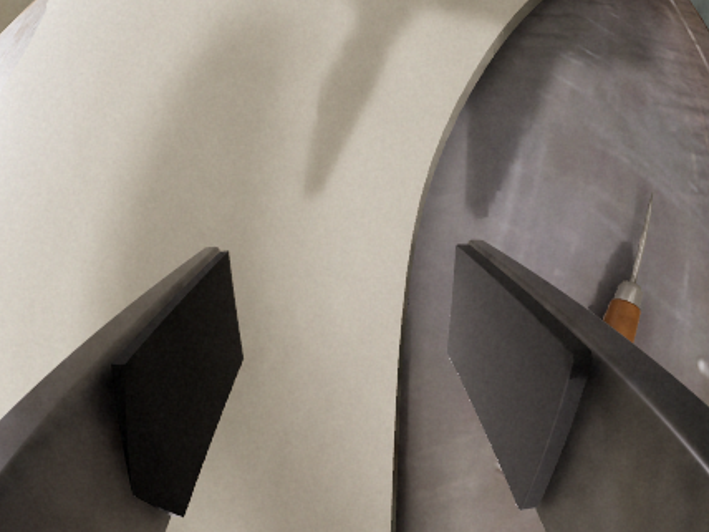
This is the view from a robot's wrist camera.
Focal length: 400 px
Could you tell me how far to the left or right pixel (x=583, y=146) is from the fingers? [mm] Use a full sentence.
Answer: Relative to the jaws, the side-to-side position of pixel (x=583, y=146) is 90 millimetres right.
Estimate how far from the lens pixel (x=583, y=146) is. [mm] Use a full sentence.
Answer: Looking through the camera, pixel (x=583, y=146) is about 118 millimetres away.
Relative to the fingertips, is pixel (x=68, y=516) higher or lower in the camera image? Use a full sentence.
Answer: In the camera image, pixel (x=68, y=516) appears lower than the fingertips.
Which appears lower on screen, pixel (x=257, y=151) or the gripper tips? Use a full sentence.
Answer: In the picture, the gripper tips appear lower than pixel (x=257, y=151).
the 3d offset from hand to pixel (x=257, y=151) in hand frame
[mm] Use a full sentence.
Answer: Your fingertips get to pixel (x=257, y=151) if you move the hand 33 millimetres left, 35 millimetres up and 72 millimetres forward.
